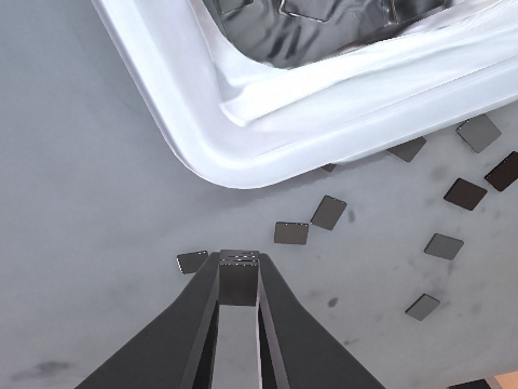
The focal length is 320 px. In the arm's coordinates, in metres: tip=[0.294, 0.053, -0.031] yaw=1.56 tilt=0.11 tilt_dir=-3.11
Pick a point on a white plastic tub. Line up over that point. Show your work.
White plastic tub: pixel (492, 80)
Spot straight below the gripper: (242, 186)
Offset right in the image ≈ 0.069 m
Offset up in the image ≈ 0.062 m
Image right, in the arm's axes = (cos(yaw), sin(yaw)) = (cos(1.56), sin(1.56)) = (0.011, 1.000)
Image up, in the arm's axes = (-sin(yaw), cos(yaw)) = (-1.000, 0.011)
Move = offset right × image right + offset up × image up = 0.069 × (0.011, 1.000) + 0.062 × (-1.000, 0.011) = (-0.061, 0.070) m
Goal = tip + move = (0.294, 0.053) + (-0.061, 0.070) = (0.233, 0.123) m
Distance to move = √((-0.061)² + 0.070²) = 0.093 m
Lined up before the move (within 0.02 m)? 0.093 ≥ 0.02, so no
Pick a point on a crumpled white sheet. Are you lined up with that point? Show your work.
Crumpled white sheet: pixel (259, 83)
Spot straight below the gripper: (242, 186)
Offset right in the image ≈ 0.005 m
Offset up in the image ≈ 0.054 m
Image right, in the arm's axes = (cos(yaw), sin(yaw)) = (cos(1.56), sin(1.56)) = (0.011, 1.000)
Image up, in the arm's axes = (-sin(yaw), cos(yaw)) = (-1.000, 0.011)
Move = offset right × image right + offset up × image up = 0.005 × (0.011, 1.000) + 0.054 × (-1.000, 0.011) = (-0.054, 0.006) m
Goal = tip + move = (0.294, 0.053) + (-0.054, 0.006) = (0.240, 0.059) m
Distance to move = √((-0.054)² + 0.006²) = 0.054 m
Lined up (within 0.02 m)? 0.054 ≥ 0.02, so no
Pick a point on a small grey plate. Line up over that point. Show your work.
Small grey plate: pixel (446, 243)
Spot straight below the gripper: (242, 186)
Offset right in the image ≈ 0.117 m
Offset up in the image ≈ -0.031 m
Image right, in the arm's axes = (cos(yaw), sin(yaw)) = (cos(1.56), sin(1.56)) = (0.011, 1.000)
Image up, in the arm's axes = (-sin(yaw), cos(yaw)) = (-1.000, 0.011)
Move = offset right × image right + offset up × image up = 0.117 × (0.011, 1.000) + (-0.031) × (-1.000, 0.011) = (0.032, 0.117) m
Goal = tip + move = (0.294, 0.053) + (0.032, 0.117) = (0.326, 0.170) m
Distance to move = √(0.032² + 0.117²) = 0.121 m
Lined up before the move (within 0.02 m)? 0.121 ≥ 0.02, so no
